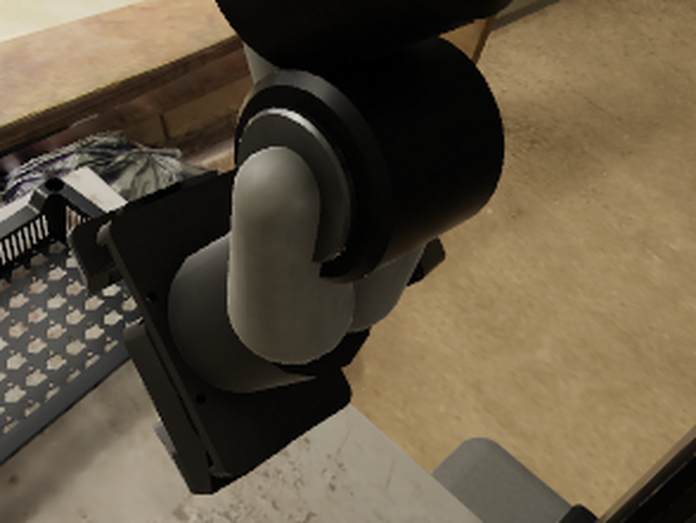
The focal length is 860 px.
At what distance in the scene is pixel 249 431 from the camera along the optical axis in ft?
1.01

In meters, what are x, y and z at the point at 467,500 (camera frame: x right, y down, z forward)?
(0.151, 0.310, 1.137)

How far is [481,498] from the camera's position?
1.14 metres

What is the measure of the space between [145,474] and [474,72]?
0.43 metres

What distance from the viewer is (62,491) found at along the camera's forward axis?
55.5 cm

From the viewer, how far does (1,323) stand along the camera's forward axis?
24.81 inches

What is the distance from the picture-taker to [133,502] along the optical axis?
0.56 meters

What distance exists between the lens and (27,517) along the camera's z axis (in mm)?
537

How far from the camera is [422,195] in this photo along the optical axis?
0.21 m

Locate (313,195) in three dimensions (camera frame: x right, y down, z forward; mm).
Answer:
(-9, -16, 212)

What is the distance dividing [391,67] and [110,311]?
492mm

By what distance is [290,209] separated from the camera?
209mm

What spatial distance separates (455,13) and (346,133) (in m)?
0.04
